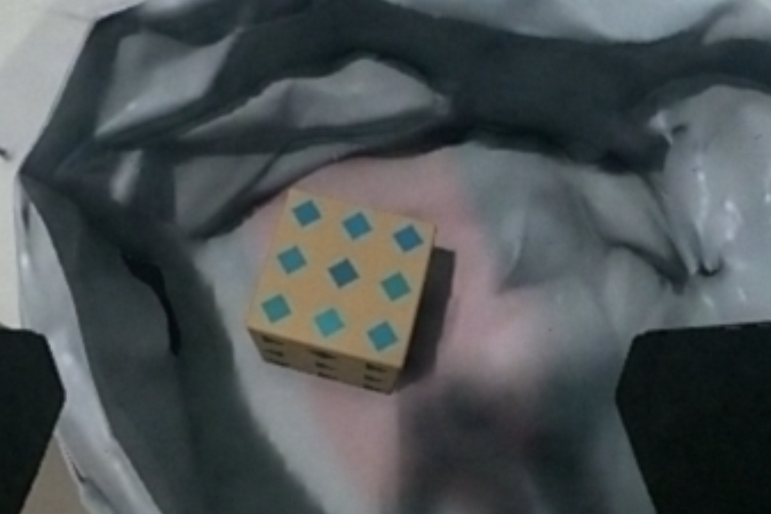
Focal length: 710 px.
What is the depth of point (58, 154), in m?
0.218
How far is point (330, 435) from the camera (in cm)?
29.2
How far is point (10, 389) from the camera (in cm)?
7.3
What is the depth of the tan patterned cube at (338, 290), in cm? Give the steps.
Real size ≈ 5.7 cm
Edge pixels: (262, 271), (416, 310)
Size in pixels = √((416 − 262)² + (310 − 271)²) = 159 px
Depth = focal length × real size ÷ size in pixels = 710 × 5.7 ÷ 159 = 25.5 cm
